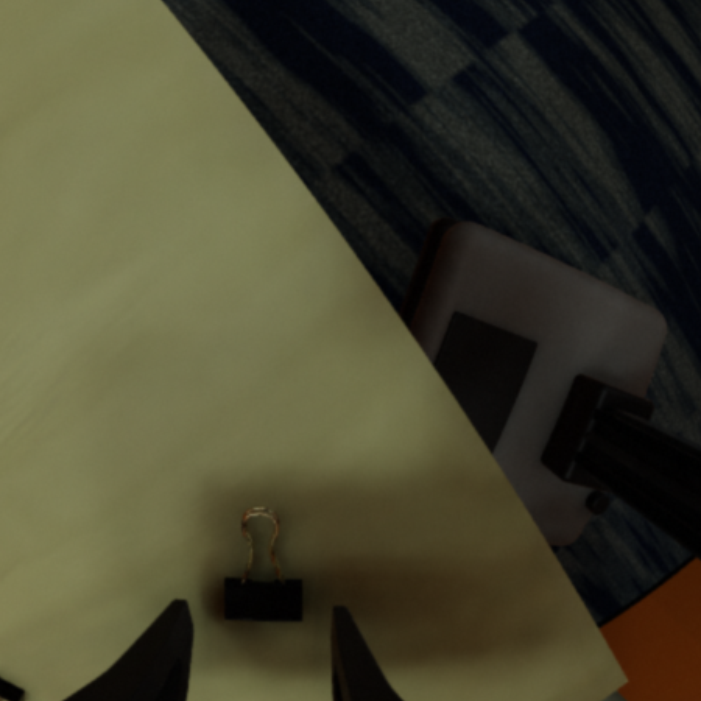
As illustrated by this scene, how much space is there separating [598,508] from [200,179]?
2.824 feet

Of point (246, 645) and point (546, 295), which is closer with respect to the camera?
point (246, 645)

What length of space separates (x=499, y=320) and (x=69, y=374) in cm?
65.0

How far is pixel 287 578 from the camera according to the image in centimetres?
11.3

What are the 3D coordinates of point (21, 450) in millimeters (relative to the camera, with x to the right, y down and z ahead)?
(-85, 30, 102)

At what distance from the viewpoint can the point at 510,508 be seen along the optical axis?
0.118m

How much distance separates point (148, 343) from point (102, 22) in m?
0.082

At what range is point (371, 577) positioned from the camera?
0.117 meters

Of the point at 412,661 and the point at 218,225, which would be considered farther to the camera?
the point at 412,661

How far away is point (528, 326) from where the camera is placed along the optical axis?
0.687 metres

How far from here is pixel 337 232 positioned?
3.94 inches

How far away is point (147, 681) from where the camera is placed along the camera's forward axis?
69mm

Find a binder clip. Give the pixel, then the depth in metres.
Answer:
[278, 594], 0.111 metres

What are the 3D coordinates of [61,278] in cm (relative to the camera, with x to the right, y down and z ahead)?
(-6.8, -1.6, 9.5)

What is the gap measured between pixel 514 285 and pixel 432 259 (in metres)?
0.143

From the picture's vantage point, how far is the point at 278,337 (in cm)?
10.3

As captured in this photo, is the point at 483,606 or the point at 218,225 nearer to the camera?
the point at 218,225

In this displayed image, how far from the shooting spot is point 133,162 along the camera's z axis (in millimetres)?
92
